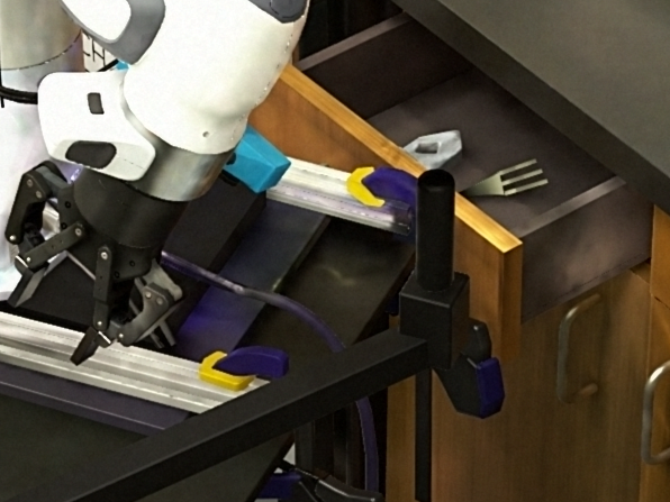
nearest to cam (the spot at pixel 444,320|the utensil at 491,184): The spot at pixel 444,320.
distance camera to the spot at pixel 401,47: 3.40 m.
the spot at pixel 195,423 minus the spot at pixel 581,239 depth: -0.67 m.
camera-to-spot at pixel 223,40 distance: 2.64 m.
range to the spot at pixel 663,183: 3.14 m.
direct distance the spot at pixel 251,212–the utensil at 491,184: 0.27 m.
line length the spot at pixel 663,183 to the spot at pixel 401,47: 0.34 m.
